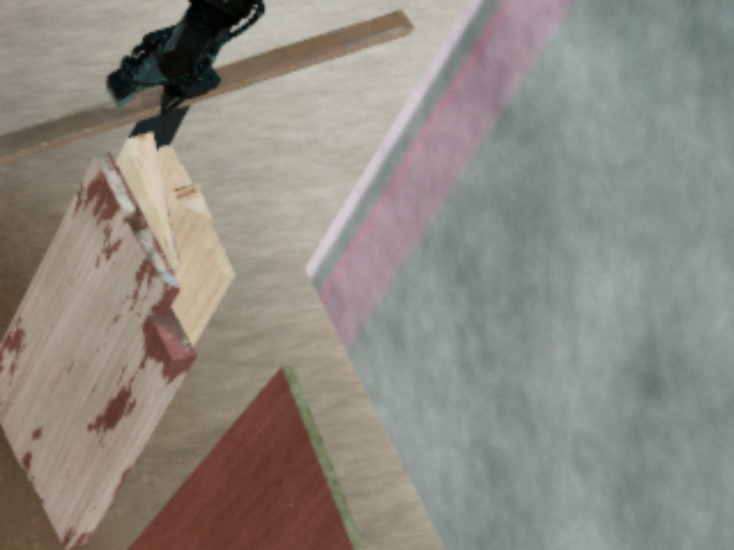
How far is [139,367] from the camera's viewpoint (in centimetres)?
429.0

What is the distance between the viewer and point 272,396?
3.577 m

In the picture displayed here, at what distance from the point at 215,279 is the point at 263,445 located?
77.1 cm

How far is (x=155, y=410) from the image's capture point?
431.7 cm

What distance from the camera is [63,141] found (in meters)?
4.109

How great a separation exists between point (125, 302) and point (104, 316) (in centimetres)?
6.4

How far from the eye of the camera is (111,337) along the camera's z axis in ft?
14.230

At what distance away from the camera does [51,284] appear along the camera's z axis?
445.0 cm

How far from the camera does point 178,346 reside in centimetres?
423.1

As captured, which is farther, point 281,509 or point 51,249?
point 51,249

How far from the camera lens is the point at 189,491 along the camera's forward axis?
3.713m

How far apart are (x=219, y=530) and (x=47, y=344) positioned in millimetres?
899

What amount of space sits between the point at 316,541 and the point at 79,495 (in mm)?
1058

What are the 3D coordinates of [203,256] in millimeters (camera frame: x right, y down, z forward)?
(-223, -25, 4315)

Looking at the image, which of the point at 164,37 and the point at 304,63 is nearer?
the point at 164,37

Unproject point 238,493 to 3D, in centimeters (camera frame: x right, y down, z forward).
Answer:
(-14.8, 25.1, 363.2)

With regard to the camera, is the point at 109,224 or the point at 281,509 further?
the point at 109,224
